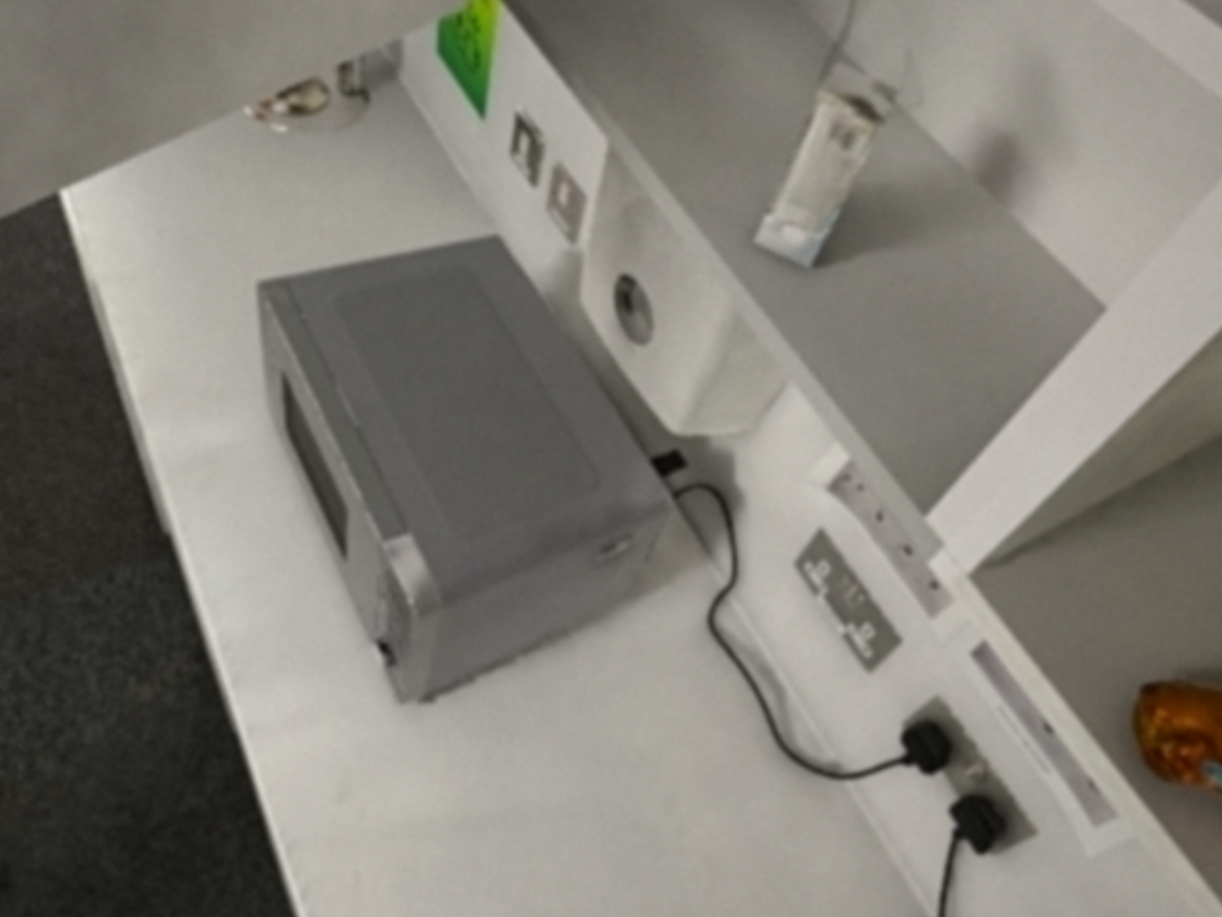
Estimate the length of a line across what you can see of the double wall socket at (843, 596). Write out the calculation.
Real span ≈ 14.7 cm
Opposite edges: (807, 543), (887, 659)
Span in the image = √((887 − 807)² + (659 − 543)²) = 141 px
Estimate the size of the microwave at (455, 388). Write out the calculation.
Real span ≈ 47.5 cm
Opposite edges: (397, 254), (561, 629)
Span in the image = √((561 − 397)² + (629 − 254)²) = 409 px
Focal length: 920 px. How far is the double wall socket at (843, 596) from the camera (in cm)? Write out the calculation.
Distance = focal length × real span ÷ span in the image = 920 × 14.7 ÷ 141 = 95.9 cm
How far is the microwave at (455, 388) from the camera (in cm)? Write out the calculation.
Distance = focal length × real span ÷ span in the image = 920 × 47.5 ÷ 409 = 106.8 cm
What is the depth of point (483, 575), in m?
0.863
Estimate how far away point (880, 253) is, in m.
0.627
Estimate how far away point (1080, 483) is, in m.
0.439
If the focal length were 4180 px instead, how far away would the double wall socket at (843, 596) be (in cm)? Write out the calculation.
Distance = focal length × real span ÷ span in the image = 4180 × 14.7 ÷ 141 = 435.8 cm
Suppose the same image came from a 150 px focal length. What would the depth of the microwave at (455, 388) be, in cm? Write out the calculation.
Distance = focal length × real span ÷ span in the image = 150 × 47.5 ÷ 409 = 17.4 cm
